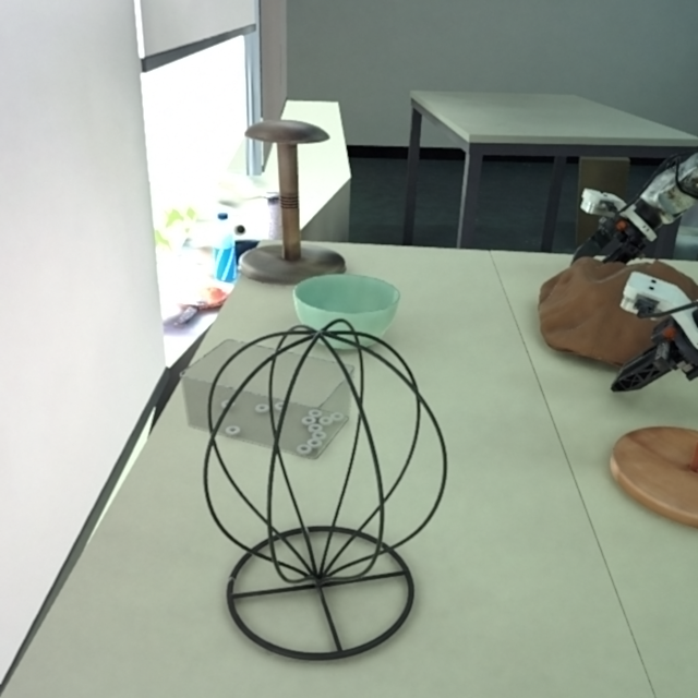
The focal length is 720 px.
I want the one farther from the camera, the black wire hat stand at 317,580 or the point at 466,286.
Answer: the point at 466,286
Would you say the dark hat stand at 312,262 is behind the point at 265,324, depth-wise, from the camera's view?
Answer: yes
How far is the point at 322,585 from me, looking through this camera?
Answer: roughly 519 millimetres
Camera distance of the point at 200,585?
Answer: roughly 522 millimetres
